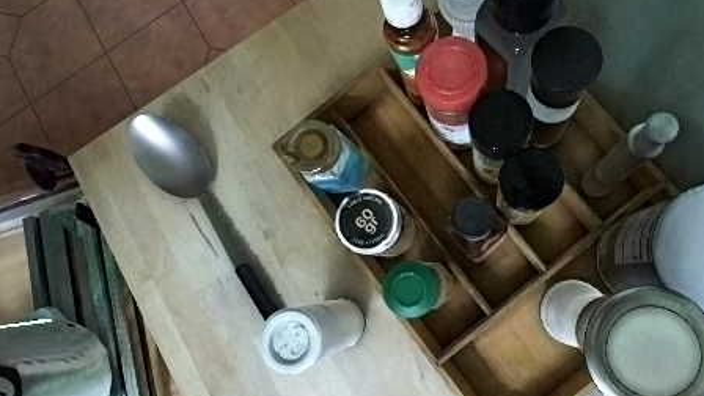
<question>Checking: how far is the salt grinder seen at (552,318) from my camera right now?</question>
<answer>29.7 centimeters</answer>
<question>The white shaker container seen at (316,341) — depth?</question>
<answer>30.7 centimeters</answer>
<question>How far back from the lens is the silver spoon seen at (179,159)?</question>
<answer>50.6 centimeters</answer>
